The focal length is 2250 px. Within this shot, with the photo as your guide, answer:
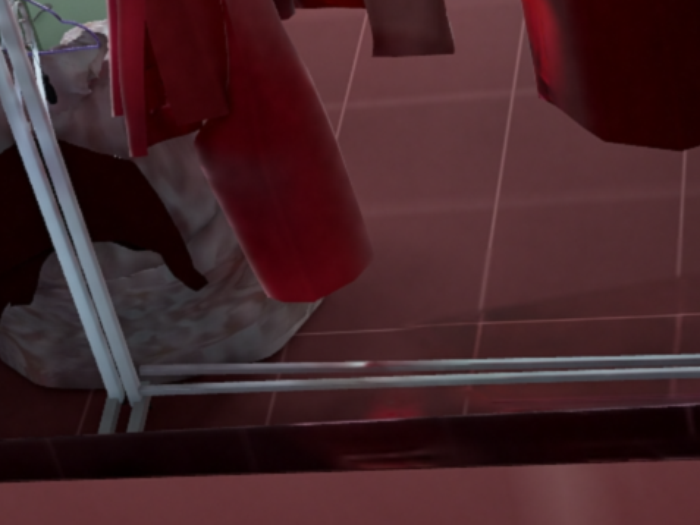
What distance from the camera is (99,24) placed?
173.76 inches

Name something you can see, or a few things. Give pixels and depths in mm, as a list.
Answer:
- dark maroon garment [5,269]: 4389 mm

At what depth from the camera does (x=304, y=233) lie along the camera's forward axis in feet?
13.313

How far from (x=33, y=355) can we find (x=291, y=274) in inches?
33.50

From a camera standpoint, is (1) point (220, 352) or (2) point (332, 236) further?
(1) point (220, 352)

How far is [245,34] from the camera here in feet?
12.634

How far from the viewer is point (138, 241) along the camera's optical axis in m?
4.349

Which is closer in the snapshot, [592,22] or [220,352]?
[592,22]

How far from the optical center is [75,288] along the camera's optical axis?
4353 mm

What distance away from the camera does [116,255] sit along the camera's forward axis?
4.476 m

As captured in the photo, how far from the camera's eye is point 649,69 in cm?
375.0

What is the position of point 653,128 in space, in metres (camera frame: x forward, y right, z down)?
(3.829, 0.514, -0.228)

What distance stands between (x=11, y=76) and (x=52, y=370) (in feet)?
2.736

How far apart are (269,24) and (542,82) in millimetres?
505

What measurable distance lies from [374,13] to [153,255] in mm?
771

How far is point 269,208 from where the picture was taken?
13.107 feet

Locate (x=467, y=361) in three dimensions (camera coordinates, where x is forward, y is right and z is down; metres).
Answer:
(4.383, 0.228, 0.193)
